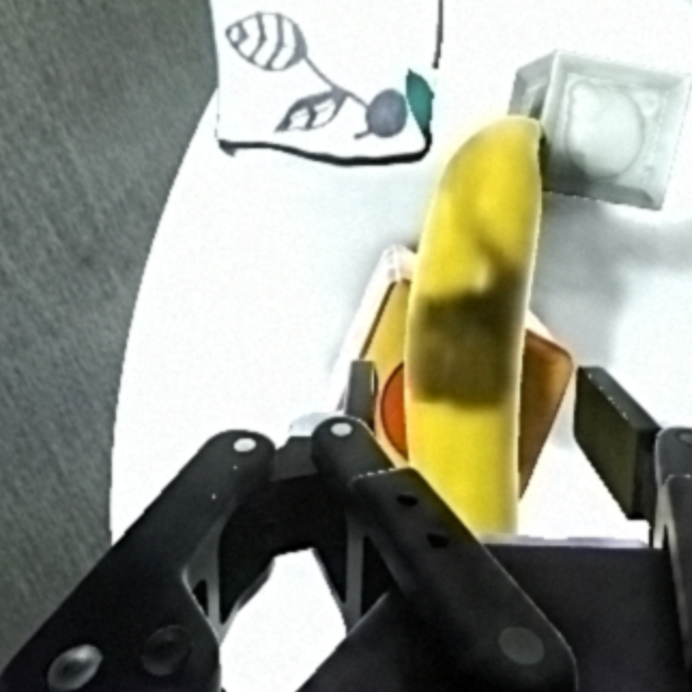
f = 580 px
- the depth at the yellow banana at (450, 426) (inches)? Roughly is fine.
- 7 inches.
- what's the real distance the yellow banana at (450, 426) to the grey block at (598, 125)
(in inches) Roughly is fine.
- 5 inches.
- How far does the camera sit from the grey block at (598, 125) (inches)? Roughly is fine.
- 8 inches.
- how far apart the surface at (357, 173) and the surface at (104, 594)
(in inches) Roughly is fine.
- 9 inches.
